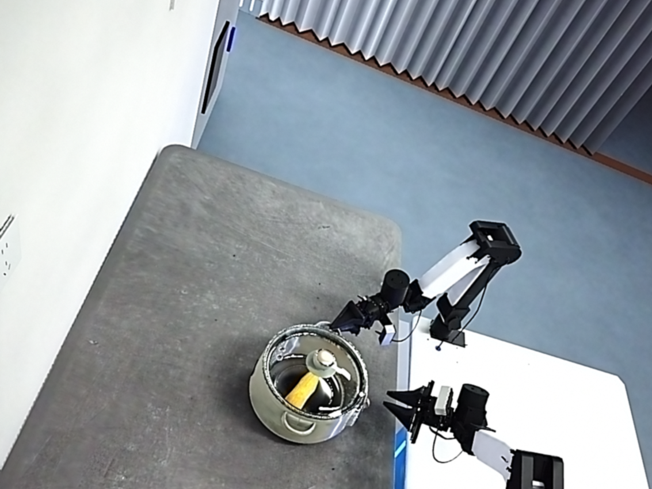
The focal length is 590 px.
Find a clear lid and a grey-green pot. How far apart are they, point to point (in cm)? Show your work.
Clear lid: at (324, 362), depth ≈ 123.2 cm
Grey-green pot: at (311, 434), depth ≈ 125.6 cm
Offset across the image ≈ 15.7 cm
Depth offset = 125.6 − 123.2 = 2.4 cm
Distance = √(offset across the image² + depth offset²) = √(15.7² + 2.4²) = 15.9 cm
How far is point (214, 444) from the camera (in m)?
1.24
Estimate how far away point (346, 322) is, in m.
1.39
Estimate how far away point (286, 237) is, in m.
1.68
